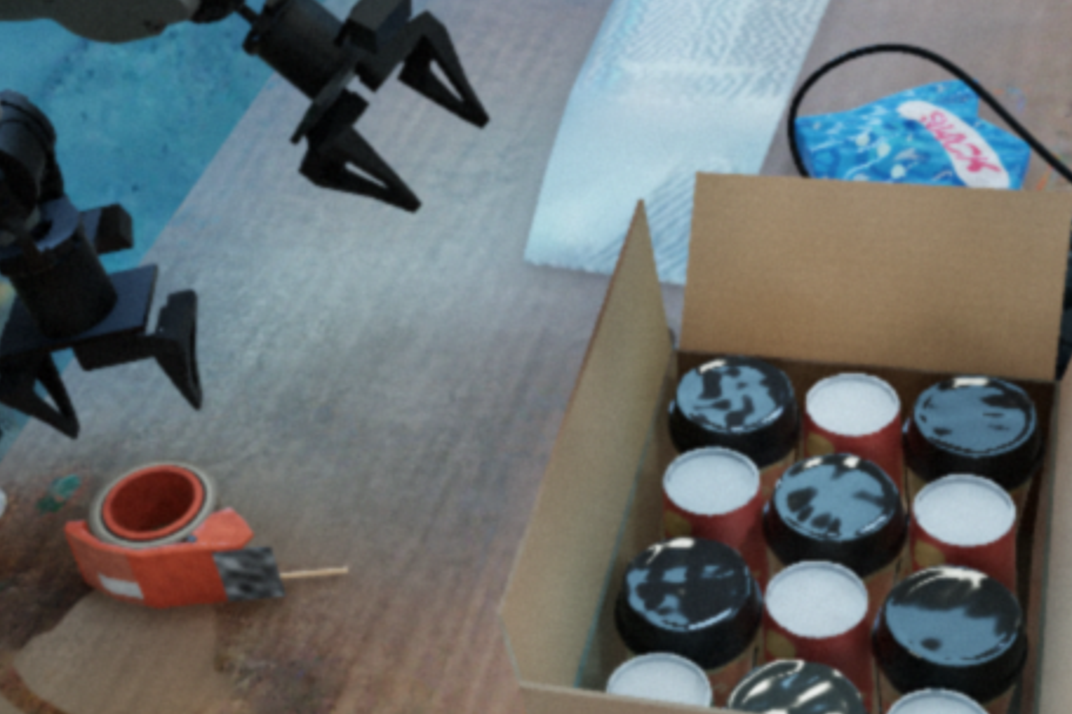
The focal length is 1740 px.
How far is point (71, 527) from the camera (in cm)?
120.8
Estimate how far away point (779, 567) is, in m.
1.031
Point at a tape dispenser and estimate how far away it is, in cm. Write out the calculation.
Pixel: (125, 567)
Opposite edges: (68, 541), (246, 525)
Size in pixels = √((246 - 68)² + (541 - 525)²) = 179 px
Physical size ≈ 12.8 cm
Distance = focal length · physical size / size in pixels = 1740 · 12.8 / 179 = 124.4 cm
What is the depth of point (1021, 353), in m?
1.081
